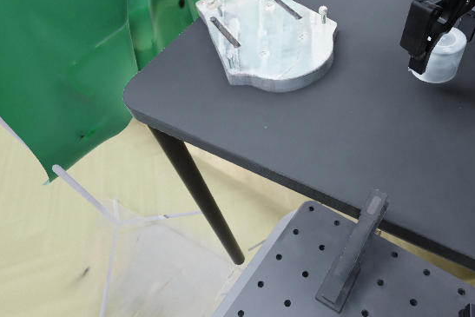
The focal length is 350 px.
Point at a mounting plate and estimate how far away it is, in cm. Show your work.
Pixel: (295, 49)
Endpoints: (219, 57), (327, 9)
Apparent size = √((327 − 219)² + (57 − 9)²) = 118 px
Actual size ≈ 17.6 cm
Distance = focal length × actual size / apparent size = 350 × 17.6 / 118 = 52.2 cm
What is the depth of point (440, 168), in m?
0.398
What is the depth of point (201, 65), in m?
0.553
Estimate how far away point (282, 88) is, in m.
0.493
